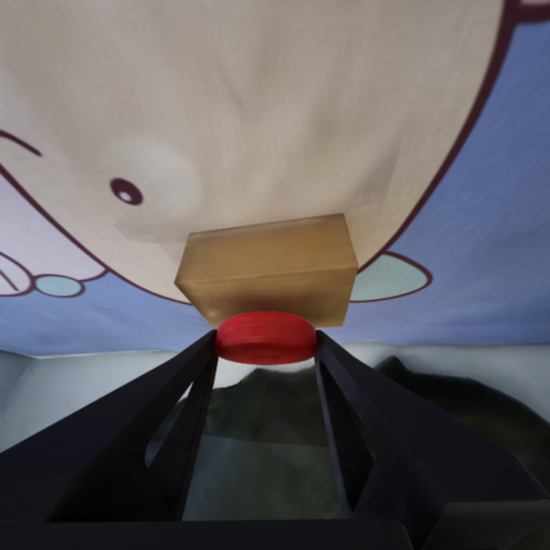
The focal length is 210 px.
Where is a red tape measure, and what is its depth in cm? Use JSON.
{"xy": [289, 332], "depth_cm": 8.8}
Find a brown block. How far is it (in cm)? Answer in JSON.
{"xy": [226, 259], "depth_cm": 10.2}
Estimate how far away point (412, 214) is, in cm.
10.9
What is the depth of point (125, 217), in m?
0.11
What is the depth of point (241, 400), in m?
0.21
